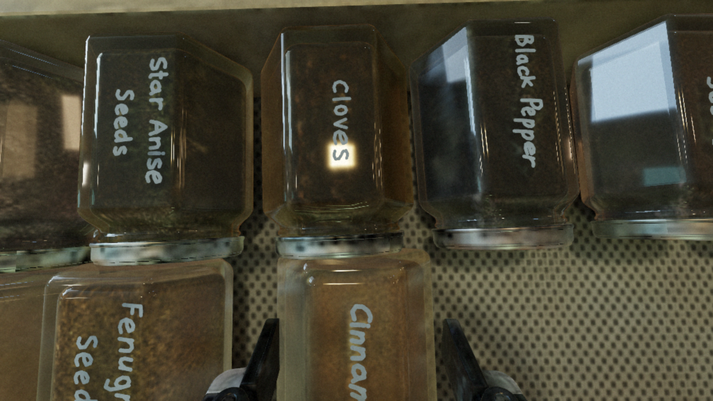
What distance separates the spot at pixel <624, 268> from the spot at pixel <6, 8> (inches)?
13.2
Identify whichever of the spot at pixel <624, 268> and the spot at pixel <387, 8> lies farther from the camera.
spot at pixel <624, 268>
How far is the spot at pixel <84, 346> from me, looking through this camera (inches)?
4.4
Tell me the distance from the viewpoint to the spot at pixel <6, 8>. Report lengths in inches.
4.6
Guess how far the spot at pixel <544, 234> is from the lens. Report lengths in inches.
4.7
